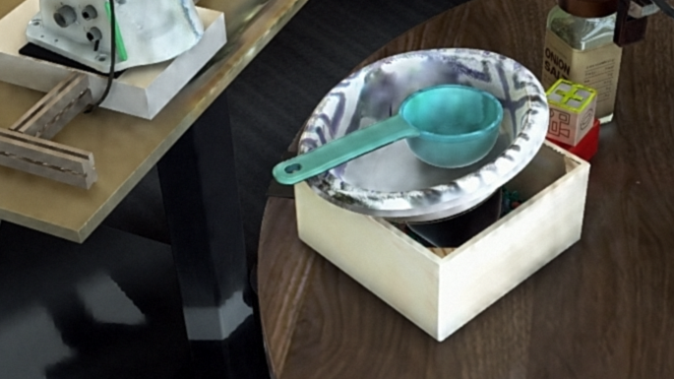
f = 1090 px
the teal measuring scoop at <451, 129> depth estimate: 0.69 m
the wooden cube block at <569, 120> vs point <174, 109> farther: point <174, 109>
camera-to-cream box at <476, 284> distance: 0.63 m
point <293, 134> vs point <163, 39> nearer: point <163, 39>
depth separation point <34, 102> to point <17, 298>: 0.50 m
depth to point <570, 196>: 0.66 m
point <151, 301> depth estimate: 1.85 m
